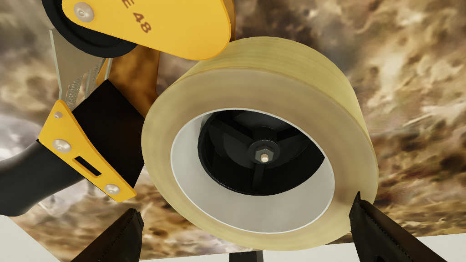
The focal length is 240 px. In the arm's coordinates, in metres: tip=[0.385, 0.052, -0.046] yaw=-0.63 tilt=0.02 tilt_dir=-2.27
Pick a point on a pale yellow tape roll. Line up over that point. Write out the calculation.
Pale yellow tape roll: at (306, 106)
Going straight down, the gripper lands at: (242, 139)
Gap right in the image ≈ 0.022 m
Gap up in the image ≈ 0.042 m
Image right, in the arm's axes = (cos(yaw), sin(yaw)) = (cos(-0.63), sin(-0.63)) = (0.808, -0.589)
Image up, in the arm's axes = (-sin(yaw), cos(yaw)) = (0.589, 0.808)
Move = gap right * image right + gap up * image up = 0.022 * (0.808, -0.589) + 0.042 * (0.589, 0.808) = (0.043, 0.021) m
Target = tip + move = (0.385, 0.052) + (0.043, 0.021) = (0.428, 0.073) m
Distance to move = sqrt(0.043^2 + 0.021^2) = 0.048 m
Already lined up (within 0.02 m)? 0.048 >= 0.02, so no
